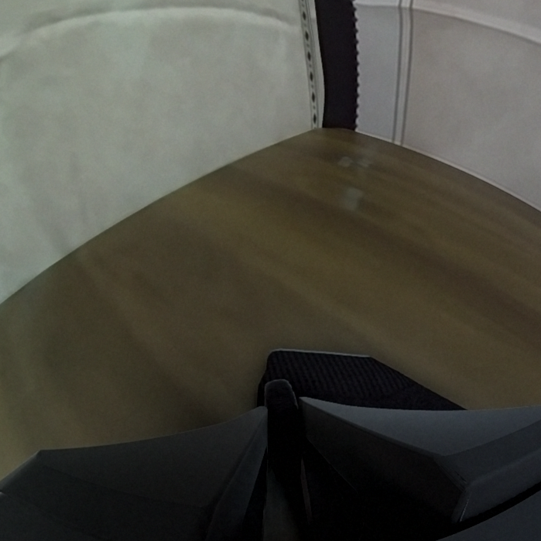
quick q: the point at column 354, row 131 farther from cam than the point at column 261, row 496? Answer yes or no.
Yes
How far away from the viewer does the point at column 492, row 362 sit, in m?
0.101 metres.
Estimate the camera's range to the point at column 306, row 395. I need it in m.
It's 0.090 metres away.
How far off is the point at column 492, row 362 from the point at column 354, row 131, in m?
It comes to 0.299 metres.
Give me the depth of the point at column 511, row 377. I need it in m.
0.094 metres from the camera.
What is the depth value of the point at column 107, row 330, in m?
The point at column 107, row 330 sits about 0.117 metres away.
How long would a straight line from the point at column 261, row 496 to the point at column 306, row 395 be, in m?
0.039 metres or so.
